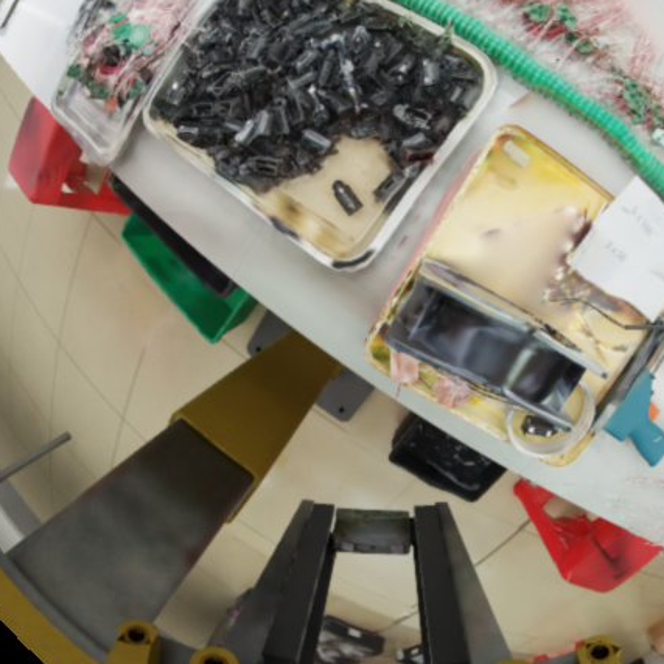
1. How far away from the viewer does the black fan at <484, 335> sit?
The z-distance from the camera to the black fan at <484, 335> is 6.3 in.
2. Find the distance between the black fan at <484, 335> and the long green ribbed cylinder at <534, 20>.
The segment joining the black fan at <484, 335> and the long green ribbed cylinder at <534, 20> has a length of 12.7 in.
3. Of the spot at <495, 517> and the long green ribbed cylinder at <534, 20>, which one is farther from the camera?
Between the long green ribbed cylinder at <534, 20> and the spot at <495, 517>, the one lying at greater depth is the spot at <495, 517>.
